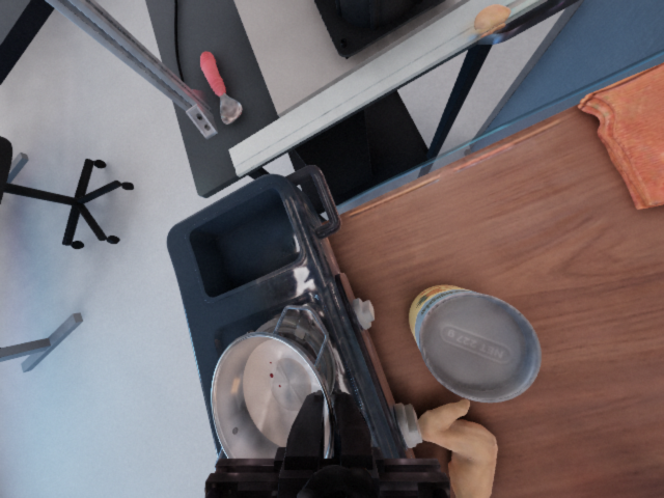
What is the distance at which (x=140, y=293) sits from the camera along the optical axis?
1199mm

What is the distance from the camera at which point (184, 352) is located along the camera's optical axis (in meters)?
1.077

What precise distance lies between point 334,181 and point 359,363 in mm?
564

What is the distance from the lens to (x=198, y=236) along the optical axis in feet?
0.679

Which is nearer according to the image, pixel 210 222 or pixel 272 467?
pixel 272 467

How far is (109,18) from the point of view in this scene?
0.172m

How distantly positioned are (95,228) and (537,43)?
2.444 metres

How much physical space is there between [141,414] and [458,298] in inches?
70.79

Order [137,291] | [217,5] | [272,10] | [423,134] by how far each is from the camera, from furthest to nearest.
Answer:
[137,291]
[423,134]
[217,5]
[272,10]

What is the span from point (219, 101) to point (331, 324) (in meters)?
0.334

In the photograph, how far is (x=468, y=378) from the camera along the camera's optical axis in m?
0.125

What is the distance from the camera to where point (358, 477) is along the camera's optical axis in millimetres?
72

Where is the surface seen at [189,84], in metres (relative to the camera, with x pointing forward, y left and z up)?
(0.290, 0.215, 0.248)

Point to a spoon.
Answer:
(210, 67)

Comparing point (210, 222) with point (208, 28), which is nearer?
point (210, 222)

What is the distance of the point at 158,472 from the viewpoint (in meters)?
1.053

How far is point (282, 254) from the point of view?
0.205 metres

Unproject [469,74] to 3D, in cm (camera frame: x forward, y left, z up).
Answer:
(36.3, -25.9, 32.9)

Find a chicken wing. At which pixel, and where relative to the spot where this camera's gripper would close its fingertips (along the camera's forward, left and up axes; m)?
(467, 459), offset (0.025, -0.107, -0.058)
